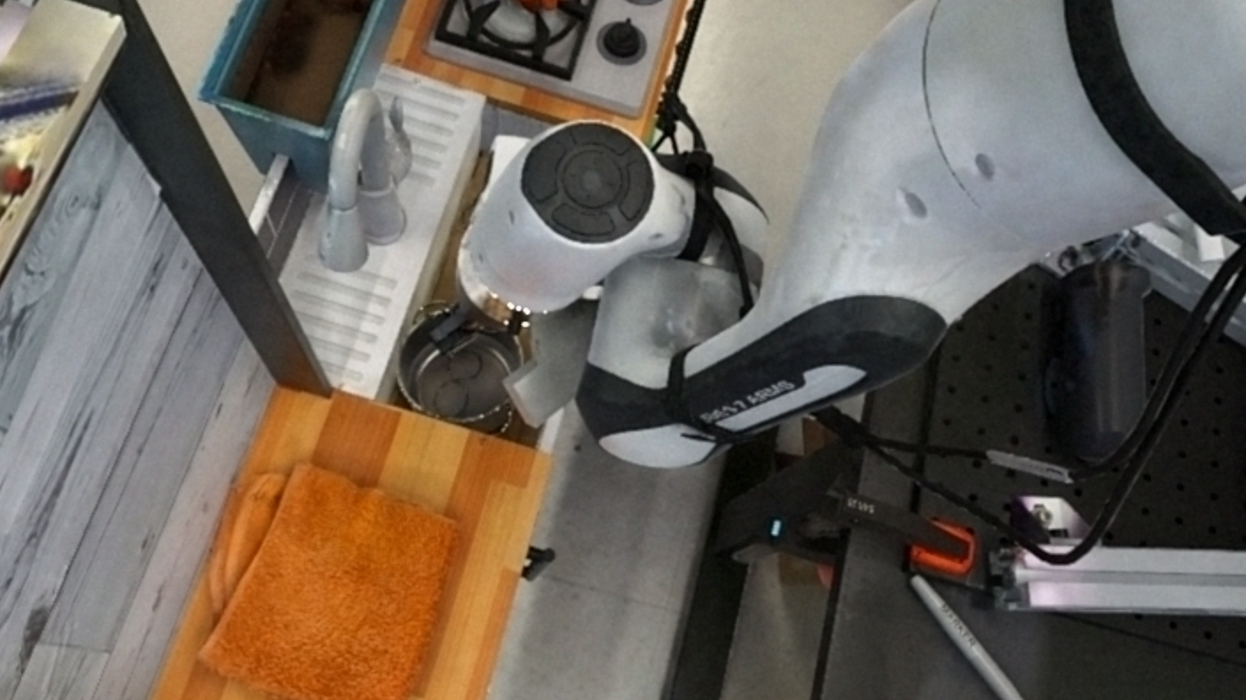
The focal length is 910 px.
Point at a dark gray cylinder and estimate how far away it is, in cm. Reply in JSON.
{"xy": [1087, 391], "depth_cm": 62.8}
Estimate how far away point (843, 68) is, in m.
1.623
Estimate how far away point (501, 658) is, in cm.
129.4
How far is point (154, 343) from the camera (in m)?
0.526
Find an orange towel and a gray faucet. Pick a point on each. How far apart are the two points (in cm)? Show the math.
Orange towel: at (350, 646), depth: about 70.2 cm
Gray faucet: at (350, 237), depth: about 65.0 cm
Gap across the image: about 30.6 cm
Depth gap = 70.2 - 65.0 = 5.2 cm
Distance = sqrt(gap across the image^2 + depth gap^2) = sqrt(30.6^2 + 5.2^2) = 31.0 cm
